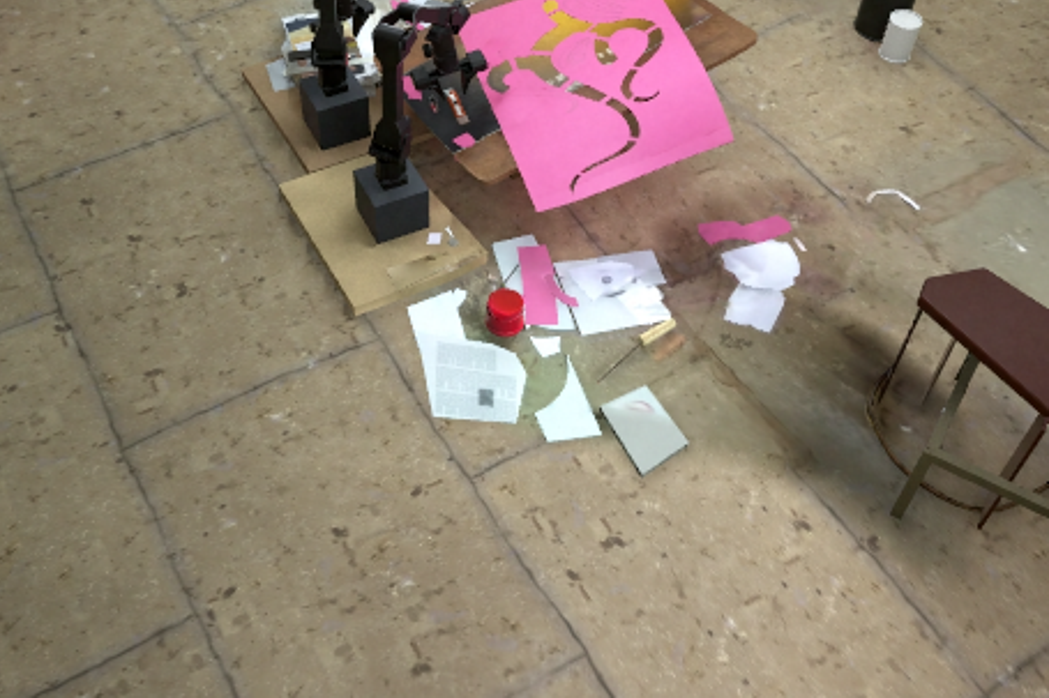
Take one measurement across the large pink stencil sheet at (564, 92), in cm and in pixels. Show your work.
Actual span ≈ 52.9 cm
Edge pixels: (495, 119), (691, 44)
Span in pixels = √((691 - 495)² + (119 - 44)²) = 210 px
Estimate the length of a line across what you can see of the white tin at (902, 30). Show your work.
Actual span ≈ 14.9 cm
Edge pixels: (892, 62), (909, 9)
Span in pixels = √((909 - 892)² + (62 - 9)²) = 56 px
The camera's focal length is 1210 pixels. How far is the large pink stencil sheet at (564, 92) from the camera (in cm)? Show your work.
Depth = focal length × actual span / span in pixels = 1210 × 52.9 / 210 = 304.8 cm
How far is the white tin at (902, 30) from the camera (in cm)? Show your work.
Depth = focal length × actual span / span in pixels = 1210 × 14.9 / 56 = 321.9 cm
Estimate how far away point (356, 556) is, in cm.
245.6
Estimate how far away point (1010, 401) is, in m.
2.705
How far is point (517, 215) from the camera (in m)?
3.074
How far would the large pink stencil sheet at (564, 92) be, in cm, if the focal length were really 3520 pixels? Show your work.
Depth = focal length × actual span / span in pixels = 3520 × 52.9 / 210 = 886.7 cm
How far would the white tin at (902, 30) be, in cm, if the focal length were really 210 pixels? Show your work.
Depth = focal length × actual span / span in pixels = 210 × 14.9 / 56 = 55.9 cm
